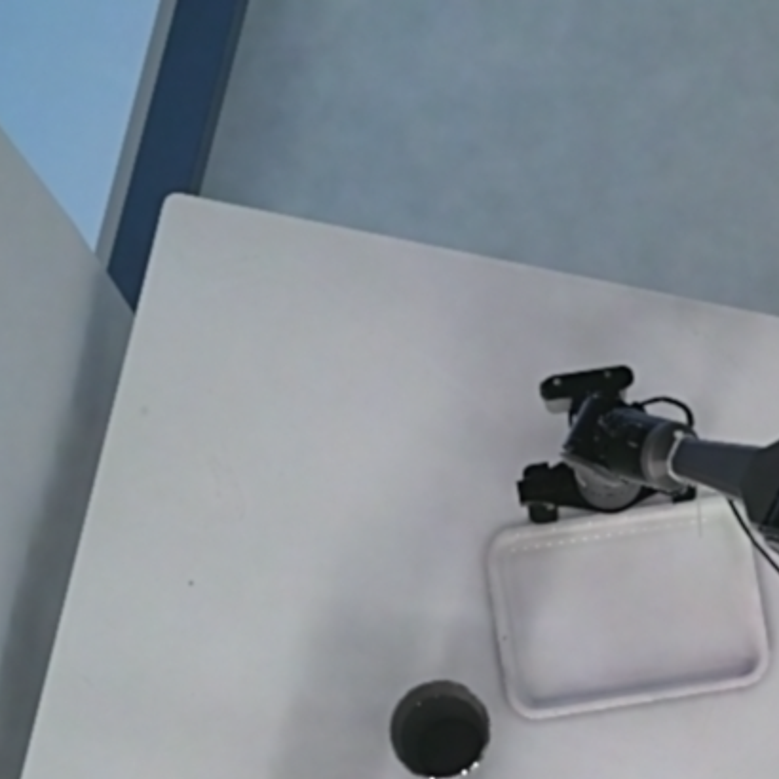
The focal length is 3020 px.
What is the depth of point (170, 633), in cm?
273.7
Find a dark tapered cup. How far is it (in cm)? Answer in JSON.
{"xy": [449, 728], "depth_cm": 263.6}
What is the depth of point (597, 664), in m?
2.727
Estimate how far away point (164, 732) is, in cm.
272.4
